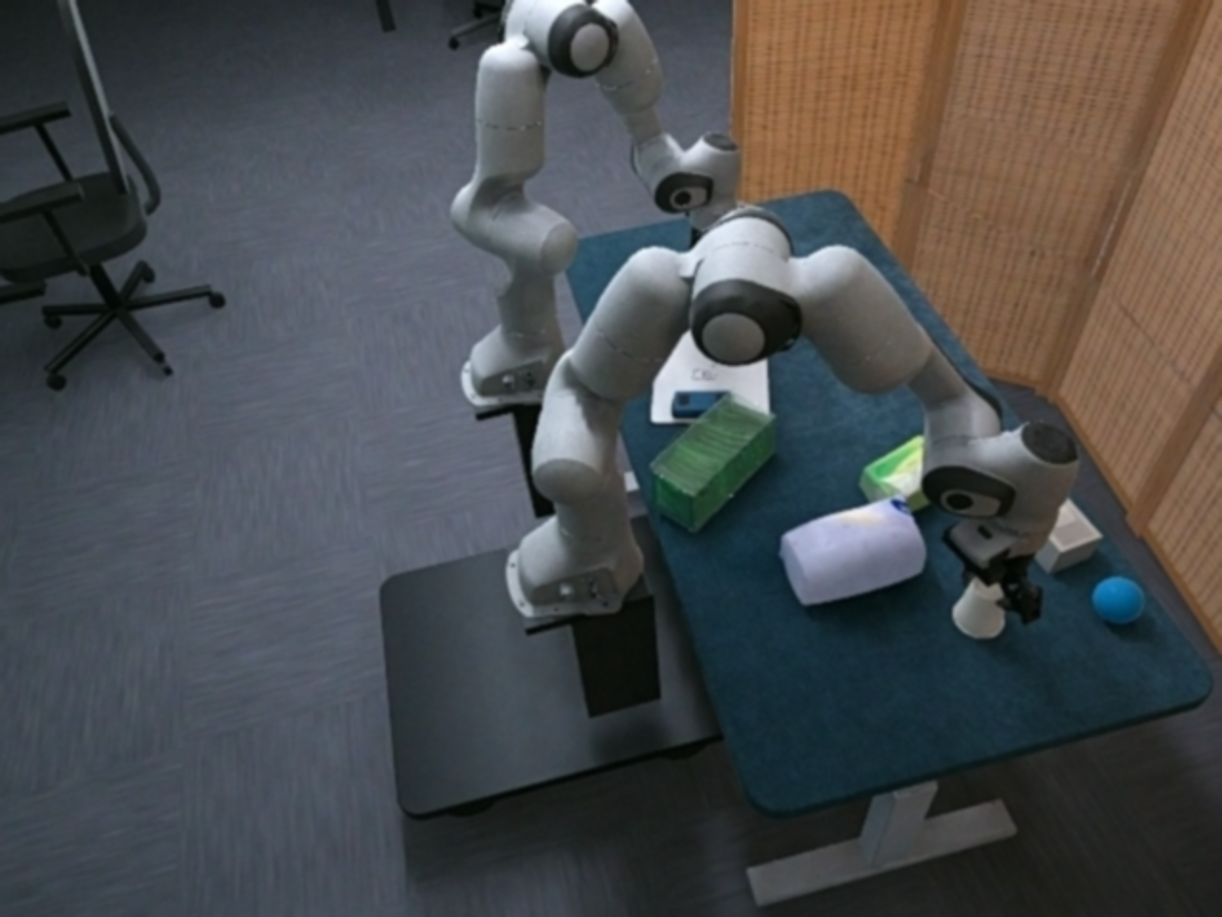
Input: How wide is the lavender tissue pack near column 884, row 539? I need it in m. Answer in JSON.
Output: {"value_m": 0.13}
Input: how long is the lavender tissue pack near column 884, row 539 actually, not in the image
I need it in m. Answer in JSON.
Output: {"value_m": 0.21}
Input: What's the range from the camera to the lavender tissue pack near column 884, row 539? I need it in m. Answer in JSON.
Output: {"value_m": 1.41}
